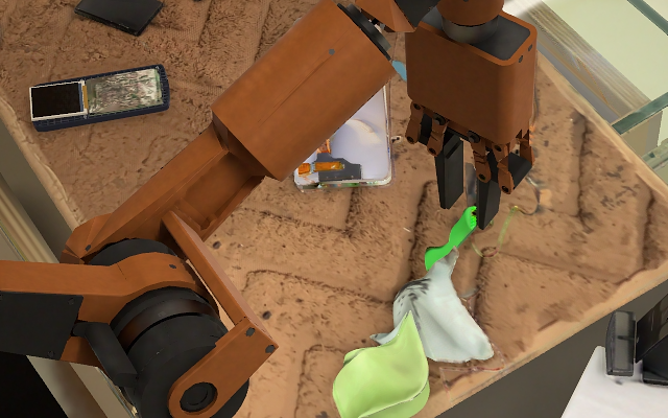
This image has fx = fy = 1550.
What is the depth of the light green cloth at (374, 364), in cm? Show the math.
Physical size ≈ 5.9 cm
Endpoints: (343, 364), (427, 364)
Size in pixels = 427 − 343 = 84 px
Depth = focal length × physical size / size in pixels = 1550 × 5.9 / 84 = 108.9 cm
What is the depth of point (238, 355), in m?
0.78
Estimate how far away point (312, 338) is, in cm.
112.9
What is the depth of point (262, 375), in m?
1.11
